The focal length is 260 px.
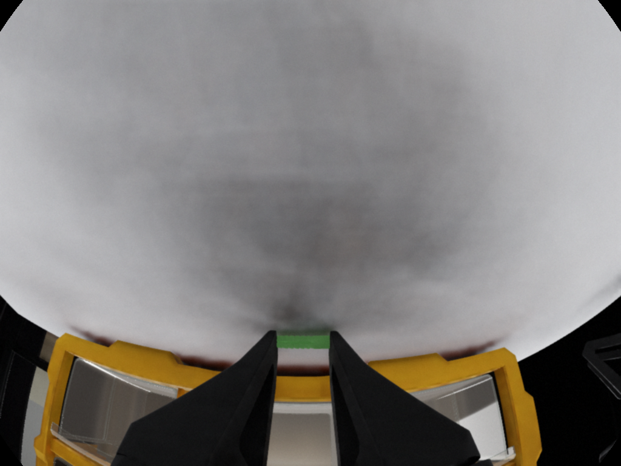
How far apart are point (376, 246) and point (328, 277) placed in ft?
0.06

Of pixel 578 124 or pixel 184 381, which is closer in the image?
pixel 578 124

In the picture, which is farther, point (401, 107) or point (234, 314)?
point (234, 314)

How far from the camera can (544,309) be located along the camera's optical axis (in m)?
0.12

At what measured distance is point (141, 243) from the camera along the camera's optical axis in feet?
0.21

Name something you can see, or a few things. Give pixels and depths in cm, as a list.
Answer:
- green wall plug (312, 340): 10.3 cm

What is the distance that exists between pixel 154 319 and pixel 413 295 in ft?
0.39

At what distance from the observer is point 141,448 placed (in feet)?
0.09

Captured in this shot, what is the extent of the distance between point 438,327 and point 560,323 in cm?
22.2

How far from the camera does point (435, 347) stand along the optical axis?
14.3 cm

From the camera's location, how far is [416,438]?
33mm

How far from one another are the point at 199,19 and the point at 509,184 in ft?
0.24

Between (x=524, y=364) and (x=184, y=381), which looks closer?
(x=184, y=381)

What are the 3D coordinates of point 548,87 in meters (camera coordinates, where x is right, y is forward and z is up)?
(0.049, 0.030, 0.030)

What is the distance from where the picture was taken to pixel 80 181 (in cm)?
4.6

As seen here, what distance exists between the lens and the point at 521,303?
10.5 centimetres

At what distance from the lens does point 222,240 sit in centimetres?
6.2

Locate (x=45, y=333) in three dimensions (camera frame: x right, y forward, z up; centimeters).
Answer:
(-118.2, 62.4, -44.7)
